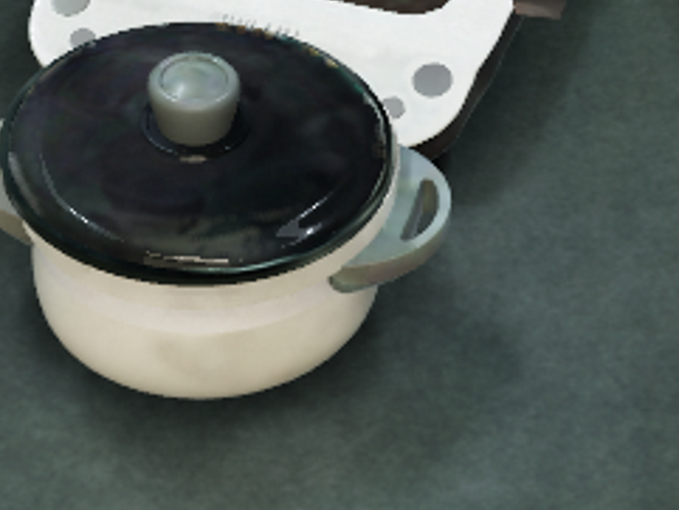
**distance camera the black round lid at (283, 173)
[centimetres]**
104.9cm

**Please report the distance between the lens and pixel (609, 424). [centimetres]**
107.5cm

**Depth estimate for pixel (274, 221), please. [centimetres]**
103.7cm

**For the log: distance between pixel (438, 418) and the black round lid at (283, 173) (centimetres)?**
9.1cm

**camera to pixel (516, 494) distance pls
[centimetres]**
105.4cm

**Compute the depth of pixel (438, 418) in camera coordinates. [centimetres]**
107.8cm

